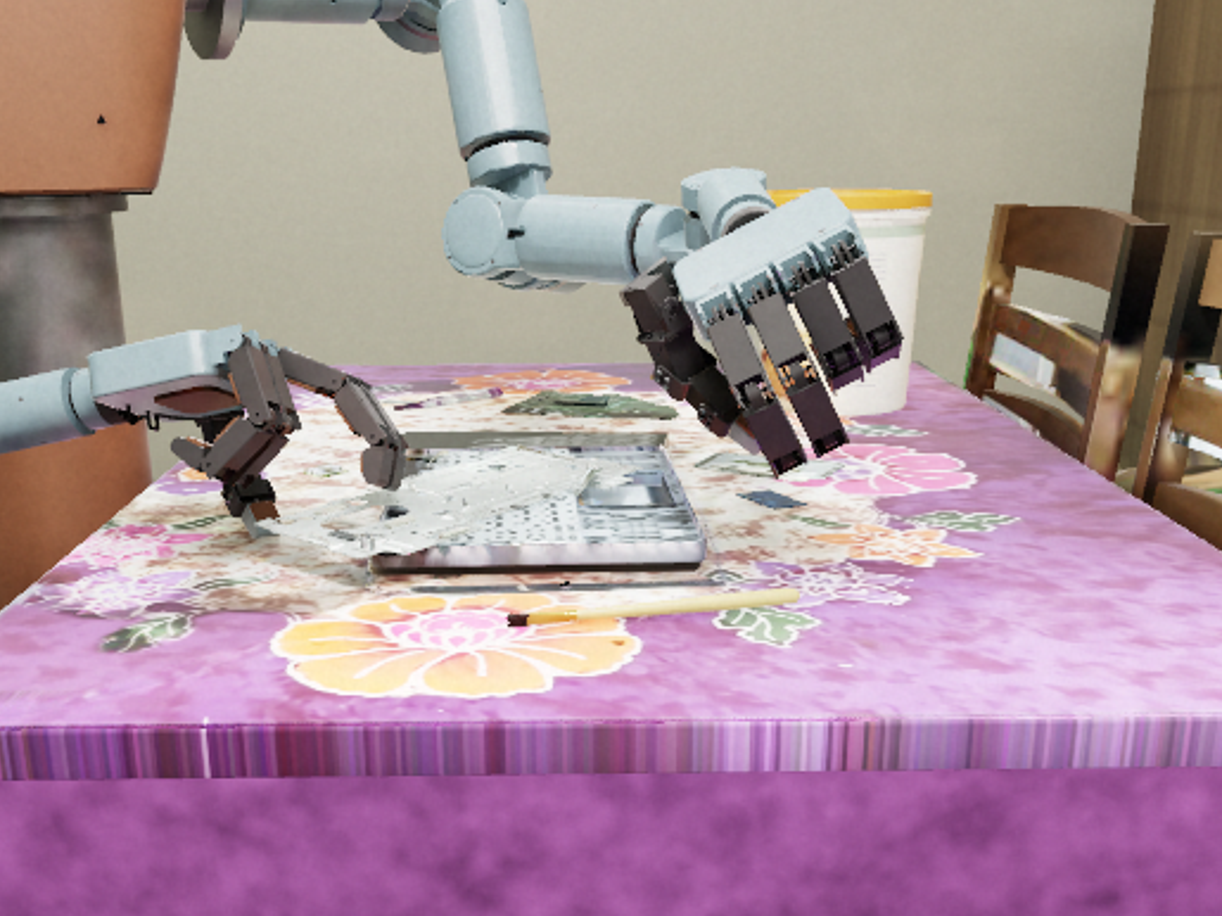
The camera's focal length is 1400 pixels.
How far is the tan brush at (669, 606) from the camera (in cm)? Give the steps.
Real span ≈ 18.2 cm
Edges: (508, 621), (799, 595)
Span in the image = √((799 - 508)² + (621 - 595)²) = 292 px
Depth = focal length · real span / span in the image = 1400 · 18.2 / 292 = 87.3 cm
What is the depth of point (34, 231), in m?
1.114
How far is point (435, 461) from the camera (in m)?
1.158
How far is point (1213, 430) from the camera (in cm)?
108.9
